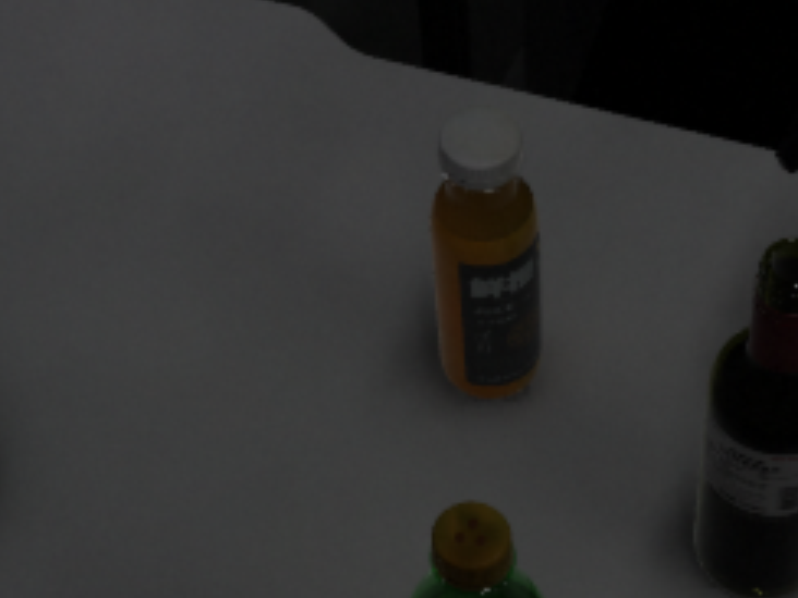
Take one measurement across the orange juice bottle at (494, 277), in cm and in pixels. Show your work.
True size ≈ 5.0 cm
Opposite edges: (435, 282), (539, 274)
Size in the image = sqrt((539 - 435)^2 + (282 - 274)^2) = 104 px
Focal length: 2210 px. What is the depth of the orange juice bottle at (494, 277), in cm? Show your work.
Depth = focal length * true size / size in the image = 2210 * 5.0 / 104 = 106.2 cm
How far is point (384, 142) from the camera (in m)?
1.271
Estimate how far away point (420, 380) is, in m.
1.167
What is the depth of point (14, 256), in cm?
125.6
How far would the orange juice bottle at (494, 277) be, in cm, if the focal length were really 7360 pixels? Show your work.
Depth = focal length * true size / size in the image = 7360 * 5.0 / 104 = 353.8 cm
